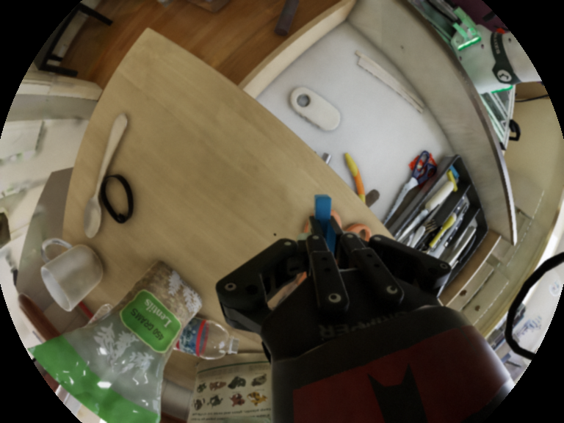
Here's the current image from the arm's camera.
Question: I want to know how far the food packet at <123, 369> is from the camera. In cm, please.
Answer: 9.8

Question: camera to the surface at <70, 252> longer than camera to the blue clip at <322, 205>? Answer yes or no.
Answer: yes

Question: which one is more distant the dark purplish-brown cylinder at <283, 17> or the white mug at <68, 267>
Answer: dark purplish-brown cylinder

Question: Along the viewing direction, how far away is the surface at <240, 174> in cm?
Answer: 20.4

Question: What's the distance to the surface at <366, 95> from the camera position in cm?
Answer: 34.5

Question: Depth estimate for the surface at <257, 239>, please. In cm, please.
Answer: 22.7

